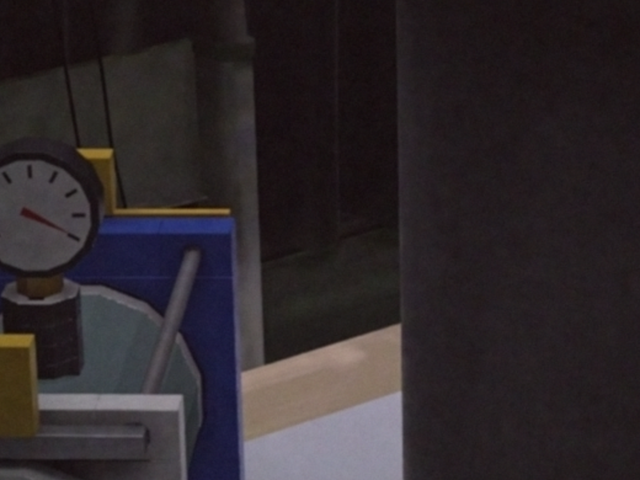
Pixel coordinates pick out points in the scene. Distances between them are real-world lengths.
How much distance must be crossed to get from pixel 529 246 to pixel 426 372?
0.04m

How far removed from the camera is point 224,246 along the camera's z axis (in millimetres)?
1063

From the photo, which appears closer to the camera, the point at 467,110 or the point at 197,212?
the point at 467,110

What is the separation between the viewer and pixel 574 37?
0.42 meters

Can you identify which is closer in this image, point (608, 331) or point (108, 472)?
point (608, 331)

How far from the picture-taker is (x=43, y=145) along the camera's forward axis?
0.97 m

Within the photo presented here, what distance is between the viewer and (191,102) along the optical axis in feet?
8.58

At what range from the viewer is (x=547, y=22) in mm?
424

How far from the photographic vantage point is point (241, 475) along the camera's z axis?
1100 millimetres

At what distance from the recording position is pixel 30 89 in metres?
2.51

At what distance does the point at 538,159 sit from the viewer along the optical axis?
434mm

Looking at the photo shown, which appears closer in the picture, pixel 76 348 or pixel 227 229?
pixel 76 348

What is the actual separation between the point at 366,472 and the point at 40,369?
0.770ft

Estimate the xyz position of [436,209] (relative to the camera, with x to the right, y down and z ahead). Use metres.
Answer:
(0.018, -0.005, 0.458)

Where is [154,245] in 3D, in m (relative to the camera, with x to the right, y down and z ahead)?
(-0.059, 0.002, 1.064)

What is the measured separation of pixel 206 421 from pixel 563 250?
2.165 feet

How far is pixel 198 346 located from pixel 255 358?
161.9 cm

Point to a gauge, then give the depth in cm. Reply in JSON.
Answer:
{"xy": [51, 204], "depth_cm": 97.4}
